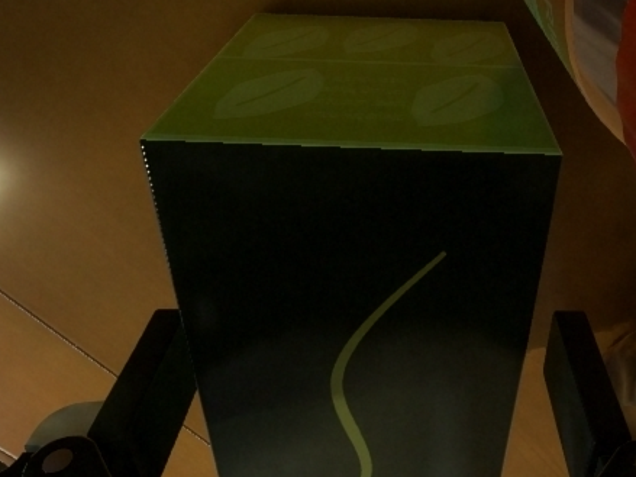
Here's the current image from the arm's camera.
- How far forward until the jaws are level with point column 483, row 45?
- 2.2 centimetres.
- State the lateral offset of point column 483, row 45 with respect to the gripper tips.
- Right 2.7 centimetres.
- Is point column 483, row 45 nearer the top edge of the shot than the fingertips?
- Yes.
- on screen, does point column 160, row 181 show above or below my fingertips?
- Above.
